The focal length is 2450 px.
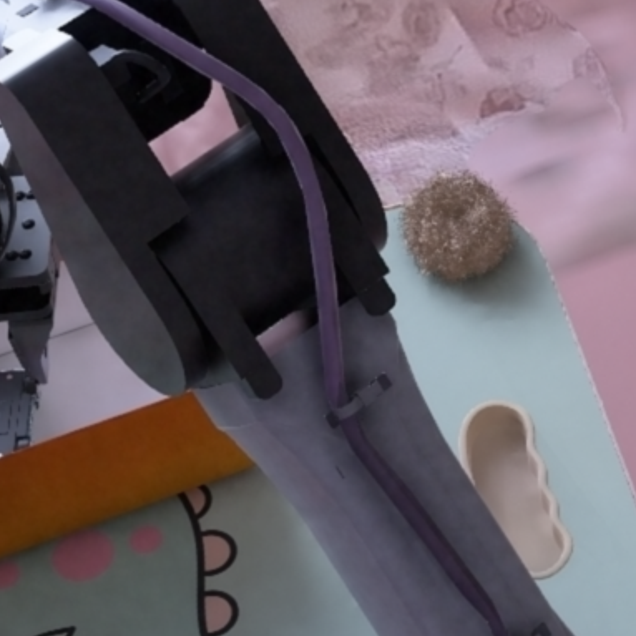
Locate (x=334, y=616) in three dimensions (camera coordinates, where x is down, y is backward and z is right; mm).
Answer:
(139, -1140, 8)

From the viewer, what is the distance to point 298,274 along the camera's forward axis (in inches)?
32.29

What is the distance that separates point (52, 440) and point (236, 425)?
32.4 cm

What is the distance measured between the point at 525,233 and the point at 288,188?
19.14 inches

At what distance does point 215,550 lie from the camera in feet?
3.851

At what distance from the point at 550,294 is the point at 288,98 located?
46.3 cm

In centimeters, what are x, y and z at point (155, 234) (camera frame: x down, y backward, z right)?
(-2.7, -79.5, -5.3)

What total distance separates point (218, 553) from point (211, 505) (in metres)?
0.029

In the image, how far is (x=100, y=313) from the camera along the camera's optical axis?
0.839 meters

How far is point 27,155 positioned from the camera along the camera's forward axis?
805 millimetres

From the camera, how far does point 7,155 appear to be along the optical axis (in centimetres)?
113.0

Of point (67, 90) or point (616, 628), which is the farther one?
point (616, 628)

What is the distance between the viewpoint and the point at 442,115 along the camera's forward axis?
161.7 cm

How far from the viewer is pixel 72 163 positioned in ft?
2.578

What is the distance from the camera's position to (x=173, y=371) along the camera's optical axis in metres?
0.813

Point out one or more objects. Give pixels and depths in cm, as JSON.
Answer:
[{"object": "fuzzy brown ball", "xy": [470, 239], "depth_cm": 126.1}]

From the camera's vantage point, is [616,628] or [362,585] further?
[616,628]
